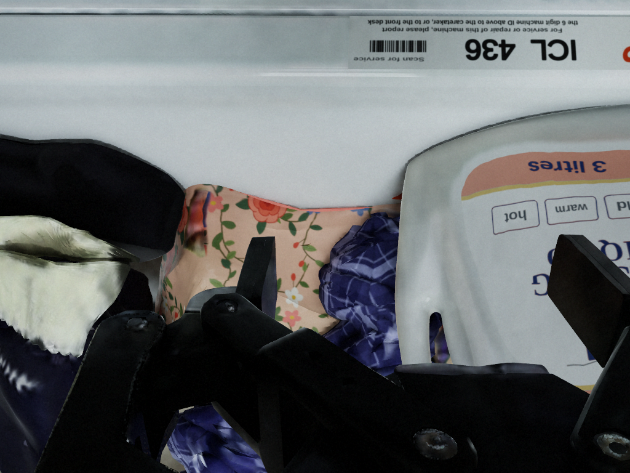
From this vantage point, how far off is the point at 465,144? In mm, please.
Somewhere near 329 mm.
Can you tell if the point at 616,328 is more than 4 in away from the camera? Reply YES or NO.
YES
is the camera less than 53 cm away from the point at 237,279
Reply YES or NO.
YES
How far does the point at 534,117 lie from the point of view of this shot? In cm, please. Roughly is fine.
I'd say 31 cm.
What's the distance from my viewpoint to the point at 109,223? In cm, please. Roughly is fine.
Somewhere near 36 cm.
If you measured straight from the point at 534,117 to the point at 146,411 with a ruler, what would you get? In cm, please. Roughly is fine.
Approximately 28 cm.
